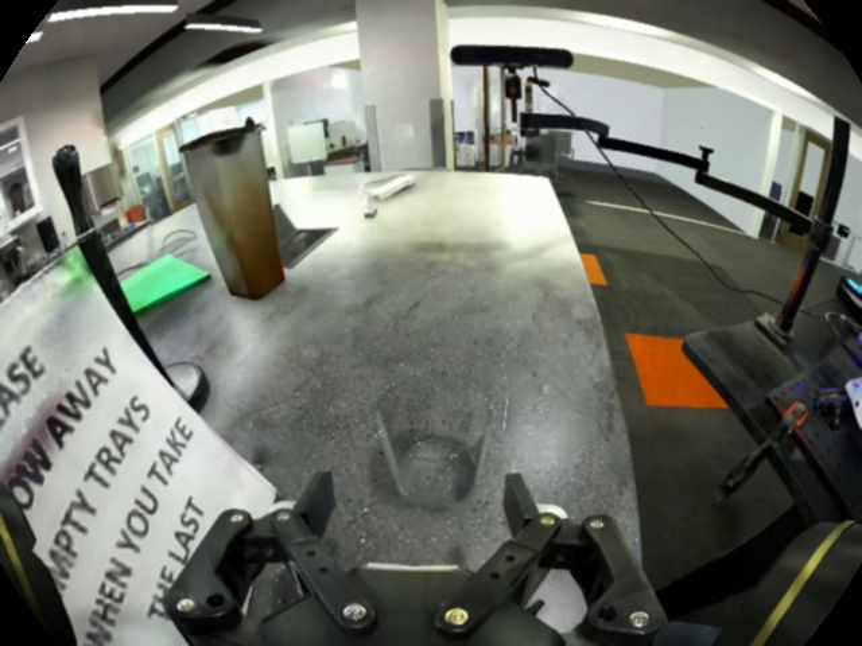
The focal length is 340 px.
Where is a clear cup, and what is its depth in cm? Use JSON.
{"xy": [457, 412], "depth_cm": 27.9}
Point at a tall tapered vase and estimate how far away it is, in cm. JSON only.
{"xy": [217, 170], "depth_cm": 39.7}
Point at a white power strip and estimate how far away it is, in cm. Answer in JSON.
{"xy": [396, 186], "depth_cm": 105.4}
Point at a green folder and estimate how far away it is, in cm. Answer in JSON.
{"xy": [143, 291], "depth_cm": 59.8}
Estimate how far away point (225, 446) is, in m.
0.221
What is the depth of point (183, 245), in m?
0.875
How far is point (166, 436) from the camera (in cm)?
16.8
